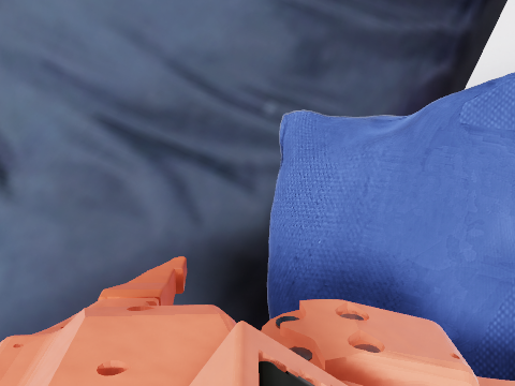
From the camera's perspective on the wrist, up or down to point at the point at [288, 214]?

Up.

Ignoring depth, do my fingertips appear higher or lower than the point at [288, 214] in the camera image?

Lower.

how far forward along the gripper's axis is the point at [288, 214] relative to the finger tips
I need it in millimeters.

16 millimeters.

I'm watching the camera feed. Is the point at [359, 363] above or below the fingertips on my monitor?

Below.

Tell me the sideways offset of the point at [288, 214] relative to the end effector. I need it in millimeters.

Right by 14 millimeters.

